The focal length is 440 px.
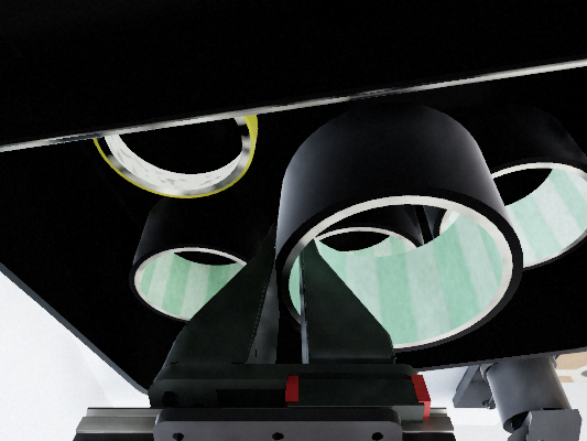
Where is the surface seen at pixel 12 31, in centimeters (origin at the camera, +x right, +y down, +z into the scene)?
(-13.5, -9.1, 21.7)

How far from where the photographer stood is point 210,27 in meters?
0.206

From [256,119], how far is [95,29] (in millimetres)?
88

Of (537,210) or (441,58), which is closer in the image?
(441,58)

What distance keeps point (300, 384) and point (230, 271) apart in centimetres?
24.2

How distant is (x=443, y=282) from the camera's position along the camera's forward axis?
186mm

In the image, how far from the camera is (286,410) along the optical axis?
0.295 ft

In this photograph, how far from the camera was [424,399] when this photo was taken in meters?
0.093

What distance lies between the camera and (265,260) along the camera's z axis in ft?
0.478

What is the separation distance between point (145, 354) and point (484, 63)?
269mm

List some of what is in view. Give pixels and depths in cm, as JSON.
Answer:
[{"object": "yellow tape roll", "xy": [198, 183], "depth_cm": 27.1}, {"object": "black tape roll", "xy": [344, 157], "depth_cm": 14.4}]

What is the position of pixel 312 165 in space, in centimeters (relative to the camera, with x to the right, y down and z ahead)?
(0.7, -1.9, 15.4)

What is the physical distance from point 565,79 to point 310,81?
0.162 meters

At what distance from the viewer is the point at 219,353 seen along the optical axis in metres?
0.106

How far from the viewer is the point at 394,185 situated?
4.95 inches

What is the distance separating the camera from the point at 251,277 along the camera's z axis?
137 mm

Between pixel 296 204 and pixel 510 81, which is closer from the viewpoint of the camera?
pixel 296 204

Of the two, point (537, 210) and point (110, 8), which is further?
point (537, 210)
